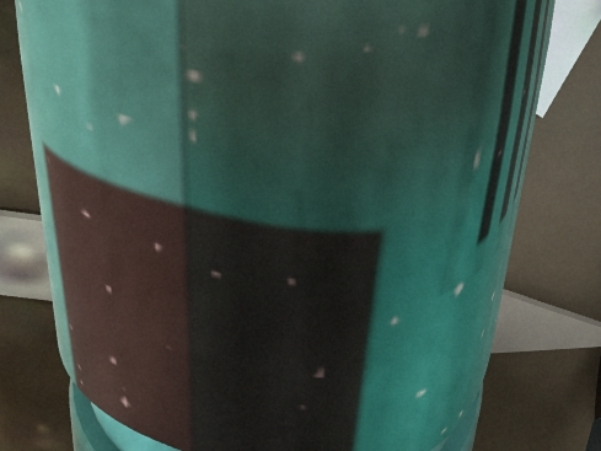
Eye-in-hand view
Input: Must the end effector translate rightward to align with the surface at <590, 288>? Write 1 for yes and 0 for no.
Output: 1
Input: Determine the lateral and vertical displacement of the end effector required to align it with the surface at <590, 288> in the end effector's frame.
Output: right by 2.7 in, down by 0.6 in
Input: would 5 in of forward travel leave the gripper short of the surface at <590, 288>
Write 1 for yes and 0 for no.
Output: 0
